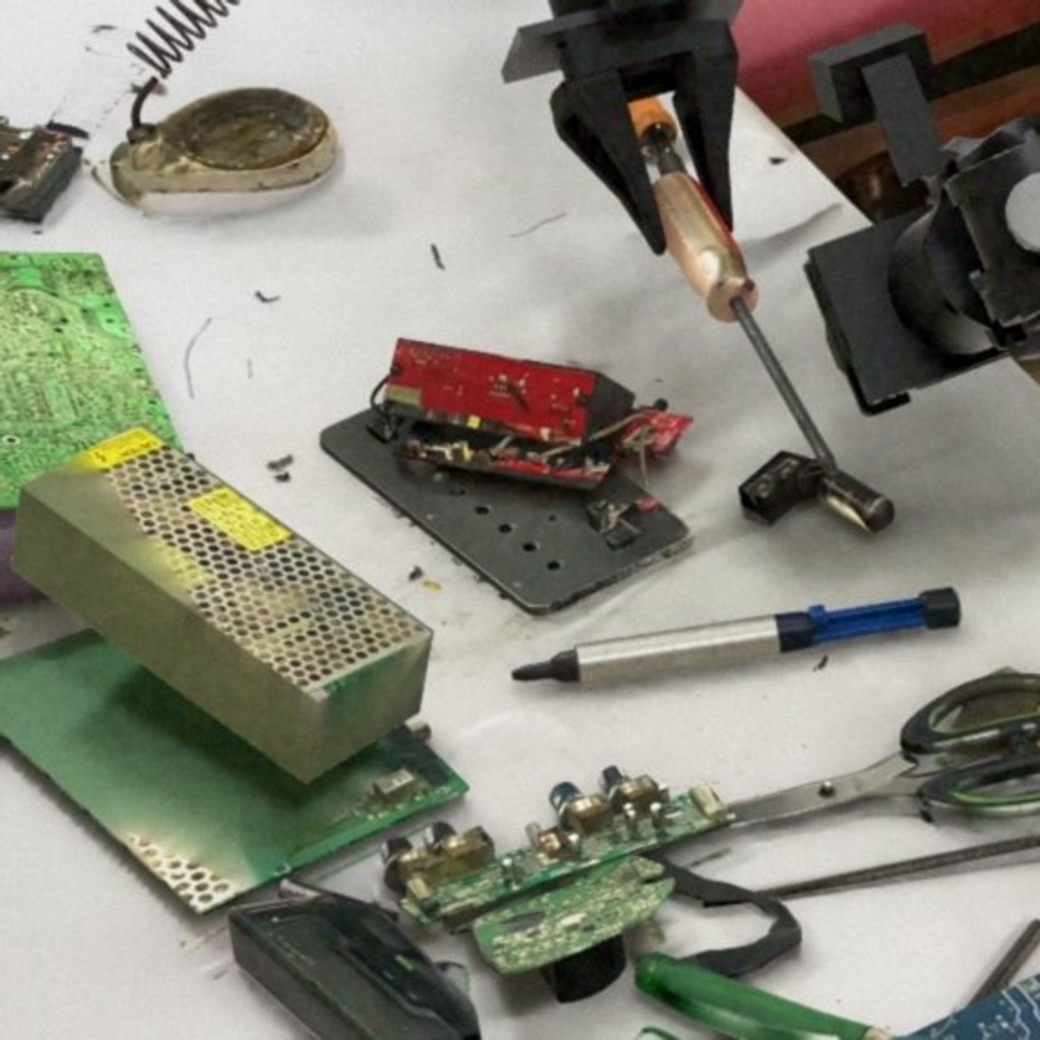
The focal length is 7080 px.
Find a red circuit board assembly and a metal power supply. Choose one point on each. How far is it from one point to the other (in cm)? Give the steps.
Red circuit board assembly: at (526, 414), depth ≈ 301.6 cm
Metal power supply: at (127, 513), depth ≈ 288.0 cm
Difference in the image plane ≈ 16.1 cm
Depth difference = 301.6 - 288.0 = 13.6 cm
Straight-line distance = √(difference in the image plane² + depth difference²) = √(16.1² + 13.6²) = 21.1 cm
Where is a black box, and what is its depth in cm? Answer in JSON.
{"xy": [387, 995], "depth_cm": 273.5}
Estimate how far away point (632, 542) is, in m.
2.99
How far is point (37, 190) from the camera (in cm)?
323.1
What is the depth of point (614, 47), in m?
2.96
